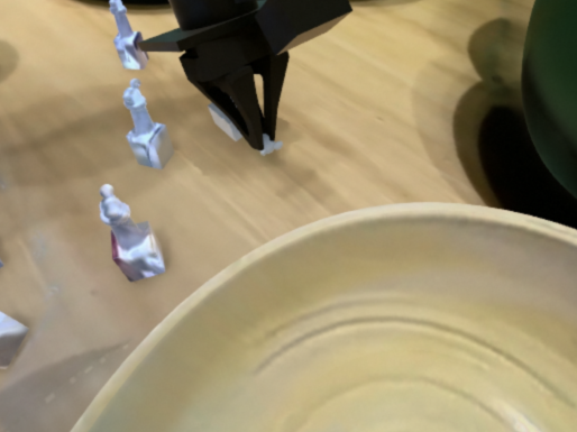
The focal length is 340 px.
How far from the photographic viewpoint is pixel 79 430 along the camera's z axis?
102 mm

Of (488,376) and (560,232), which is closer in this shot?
(560,232)

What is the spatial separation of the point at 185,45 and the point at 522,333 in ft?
0.820

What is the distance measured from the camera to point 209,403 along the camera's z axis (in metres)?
0.151

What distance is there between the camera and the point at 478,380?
189mm

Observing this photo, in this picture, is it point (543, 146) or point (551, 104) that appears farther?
point (543, 146)

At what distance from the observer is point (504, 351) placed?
0.184 meters

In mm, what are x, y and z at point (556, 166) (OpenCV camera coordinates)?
(194, -36, 235)

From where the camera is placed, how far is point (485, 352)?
188 mm

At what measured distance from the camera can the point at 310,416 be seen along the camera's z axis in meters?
0.181

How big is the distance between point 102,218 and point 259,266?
11.7 centimetres

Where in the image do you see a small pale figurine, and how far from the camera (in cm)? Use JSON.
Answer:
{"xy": [157, 147], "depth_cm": 29.6}

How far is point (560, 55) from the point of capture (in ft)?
0.657

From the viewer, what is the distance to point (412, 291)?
18.5 centimetres

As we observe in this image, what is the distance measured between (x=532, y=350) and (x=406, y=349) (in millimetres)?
66

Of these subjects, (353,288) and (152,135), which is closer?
(353,288)

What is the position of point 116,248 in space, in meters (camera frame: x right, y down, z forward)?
(-0.109, 0.021, 0.225)
